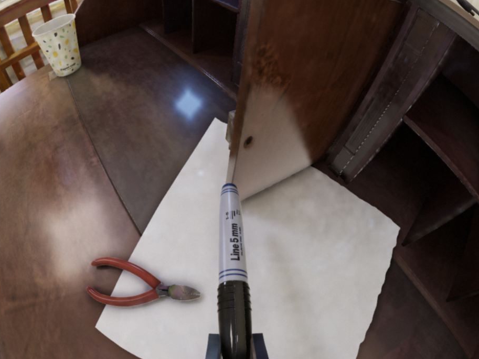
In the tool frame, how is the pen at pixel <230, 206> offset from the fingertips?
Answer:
0.2cm left / 7.9cm up / 5.4cm forward
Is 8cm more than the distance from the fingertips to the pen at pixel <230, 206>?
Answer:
No
